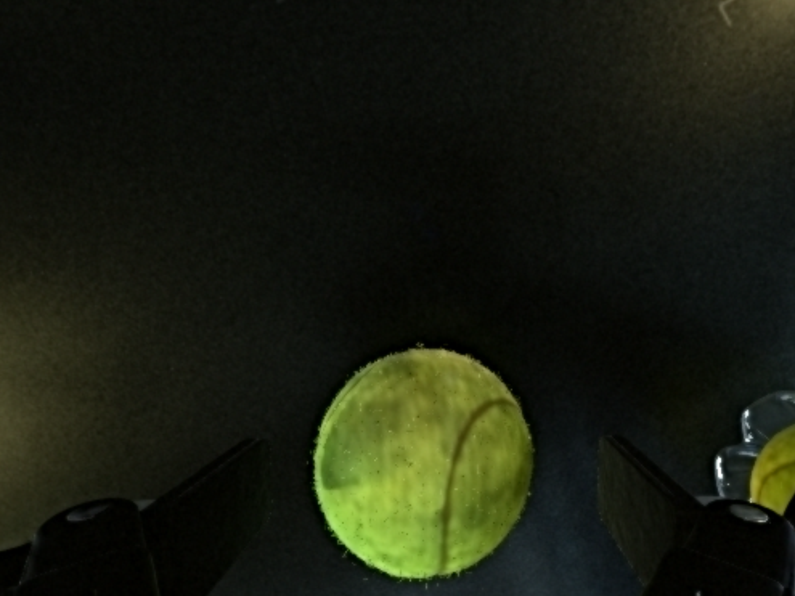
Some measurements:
**Up or down in the image to point at pixel (97, 315)?**
Go up to aim at pixel (97, 315).

**What two moves in the plane normal to the approach direction would put the TCP in line with pixel (34, 498)?**
I'd say 174 millimetres to the left and 40 millimetres down.

**Tell me whether pixel (97, 315) sits left of the fingers.**
Yes

**Pixel (97, 315): still ahead of the fingertips after they advance 20 millimetres in the direction they face?**
Yes

